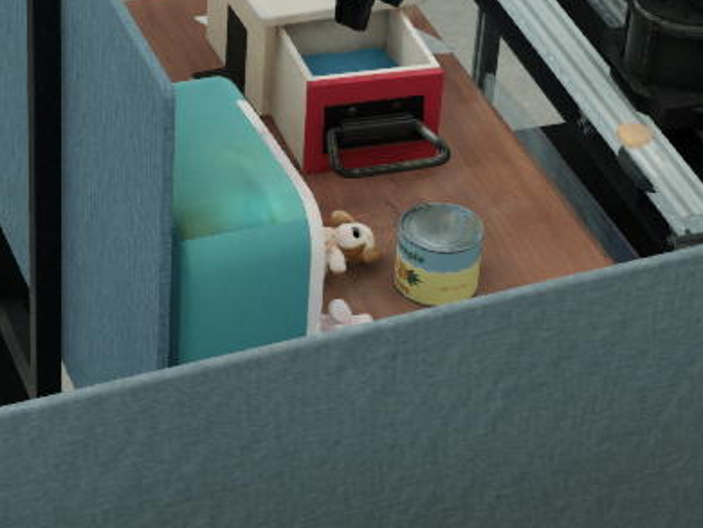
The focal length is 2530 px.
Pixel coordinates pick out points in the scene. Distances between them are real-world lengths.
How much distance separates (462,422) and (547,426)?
77 millimetres

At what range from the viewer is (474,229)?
1.91m

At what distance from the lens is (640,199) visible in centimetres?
209.5

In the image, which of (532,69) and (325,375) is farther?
(532,69)

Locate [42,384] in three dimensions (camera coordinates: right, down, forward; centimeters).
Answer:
(-24.6, 9.6, 201.6)

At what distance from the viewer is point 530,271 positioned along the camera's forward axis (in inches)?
77.09

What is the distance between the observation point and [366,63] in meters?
2.11

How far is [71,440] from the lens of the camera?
5.277 feet

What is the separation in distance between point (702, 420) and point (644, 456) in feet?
0.17

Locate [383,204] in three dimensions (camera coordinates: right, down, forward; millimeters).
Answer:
(25, -47, 2019)

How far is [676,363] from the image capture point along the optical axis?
1.83 m

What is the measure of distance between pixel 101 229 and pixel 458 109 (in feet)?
1.43

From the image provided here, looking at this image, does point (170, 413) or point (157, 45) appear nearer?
point (170, 413)

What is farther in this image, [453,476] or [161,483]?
[453,476]

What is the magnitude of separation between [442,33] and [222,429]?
193.8cm

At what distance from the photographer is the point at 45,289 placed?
196.3 cm

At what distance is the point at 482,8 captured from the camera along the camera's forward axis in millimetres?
2360
